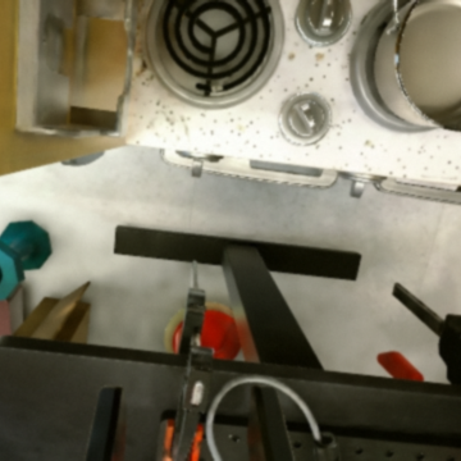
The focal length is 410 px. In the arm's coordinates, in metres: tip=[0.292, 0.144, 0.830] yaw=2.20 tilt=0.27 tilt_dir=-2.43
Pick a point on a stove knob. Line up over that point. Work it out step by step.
Stove knob: pixel (316, 16)
Where the gripper would land: (187, 161)
Gap right in the picture ≈ 0.118 m
Gap up in the picture ≈ 0.180 m
Picture right, in the arm's axes = (cos(yaw), sin(yaw)) = (cos(2.20), sin(2.20)) = (-0.589, 0.808)
Picture up, in the arm's axes = (-sin(yaw), cos(yaw)) = (-0.808, -0.589)
Move = gap right · picture right + gap up · picture up = 0.118 · (-0.589, 0.808) + 0.180 · (-0.808, -0.589) = (-0.215, -0.011) m
Goal = tip + move = (0.292, 0.144) + (-0.215, -0.011) = (0.077, 0.133) m
Distance to move = √((-0.215)² + (-0.011)²) = 0.215 m
Lined up before the move (within 0.02 m)? 0.215 ≥ 0.02, so no
